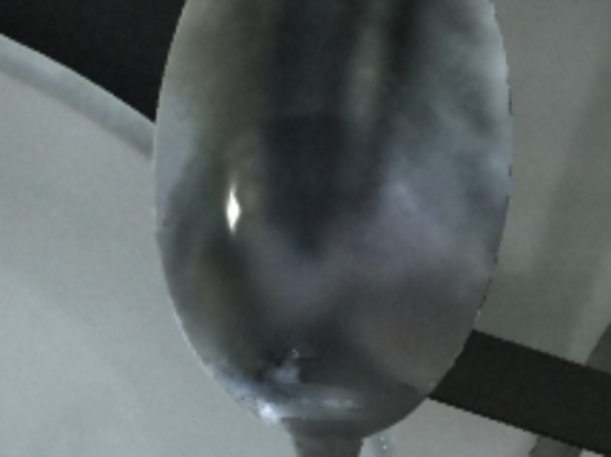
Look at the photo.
straight-line distance the silver utensil near 348,146 to the point at 117,282: 0.056 m
the silver utensil near 348,146 z distance from camera: 0.105 m
viewer distance to the point at 353,395: 0.107 m
real distance the point at 353,395 to the point at 46,80: 0.052 m
